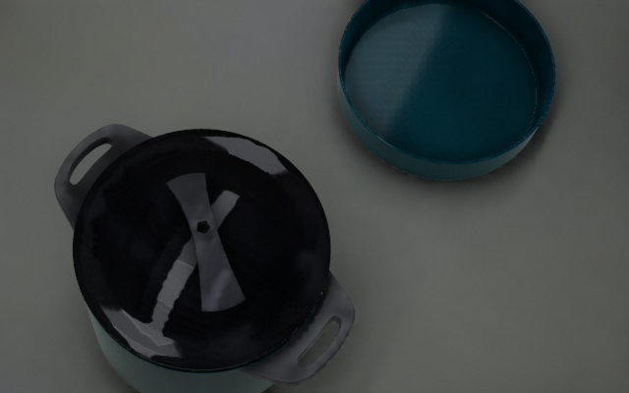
A gripper closing on the black lid located at (x=243, y=234) needs an opening of about 113 mm.
Comparing the teal pan and the black lid located at (x=243, y=234), the smaller distance from the camera belongs to the black lid.
The straight-line distance between the teal pan located at (x=463, y=97) and the black lid located at (x=243, y=234) is 190 mm.
